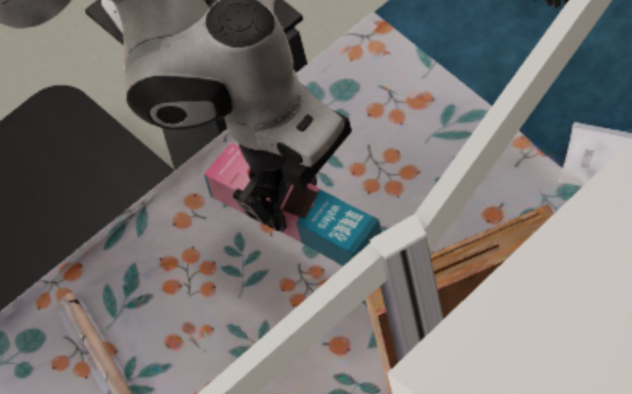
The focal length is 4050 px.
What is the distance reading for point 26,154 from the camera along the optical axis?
5.421m

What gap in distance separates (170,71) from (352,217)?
1.066 feet

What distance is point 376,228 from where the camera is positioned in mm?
4454

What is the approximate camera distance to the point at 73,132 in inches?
213.78

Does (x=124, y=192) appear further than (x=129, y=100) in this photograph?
Yes

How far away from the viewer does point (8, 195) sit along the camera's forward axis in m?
5.385

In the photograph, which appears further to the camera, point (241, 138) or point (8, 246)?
point (8, 246)

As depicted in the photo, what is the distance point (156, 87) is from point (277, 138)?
151 millimetres

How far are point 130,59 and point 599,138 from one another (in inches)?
24.06

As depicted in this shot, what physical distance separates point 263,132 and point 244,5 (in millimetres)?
152

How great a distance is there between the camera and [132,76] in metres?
4.268

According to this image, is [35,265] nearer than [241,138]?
No

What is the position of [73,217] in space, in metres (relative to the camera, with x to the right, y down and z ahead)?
(-0.320, 0.027, 5.348)

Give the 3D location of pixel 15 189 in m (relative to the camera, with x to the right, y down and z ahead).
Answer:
(-0.400, -0.011, 5.390)

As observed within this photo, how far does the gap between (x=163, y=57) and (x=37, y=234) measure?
112.6 centimetres

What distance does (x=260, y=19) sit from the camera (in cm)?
423.1

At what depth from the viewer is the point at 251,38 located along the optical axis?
13.836 ft

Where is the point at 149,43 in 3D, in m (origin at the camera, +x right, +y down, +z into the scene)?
(-0.175, -0.162, 4.271)

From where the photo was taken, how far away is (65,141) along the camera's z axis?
213.50 inches

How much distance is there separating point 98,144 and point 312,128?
1129 millimetres

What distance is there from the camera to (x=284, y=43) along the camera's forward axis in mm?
4255
